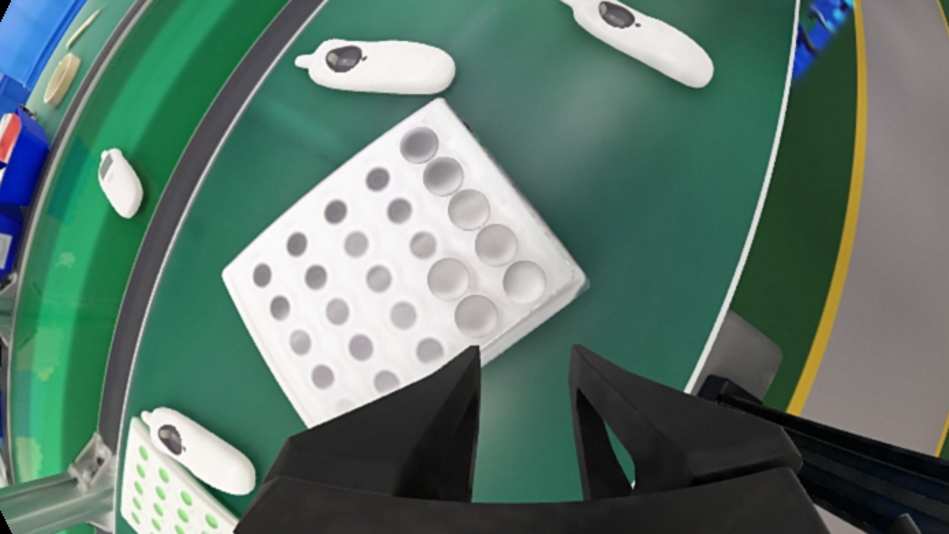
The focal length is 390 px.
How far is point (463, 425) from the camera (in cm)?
9.9
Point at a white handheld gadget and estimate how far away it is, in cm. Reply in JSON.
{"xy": [391, 59], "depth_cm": 20.4}
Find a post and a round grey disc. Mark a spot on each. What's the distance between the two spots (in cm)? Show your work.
Post: pixel (108, 450), depth: about 18.6 cm
Round grey disc: pixel (481, 321), depth: about 17.5 cm
Difference in the image plane: about 37.6 cm
Depth difference = 18.6 - 17.5 = 1.1 cm
Total distance = sqrt(difference in the image plane^2 + depth difference^2) = sqrt(37.6^2 + 1.1^2) = 37.6 cm
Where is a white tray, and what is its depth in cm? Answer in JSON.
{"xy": [355, 258], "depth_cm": 17.9}
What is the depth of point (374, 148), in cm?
18.5
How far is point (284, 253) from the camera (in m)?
0.179
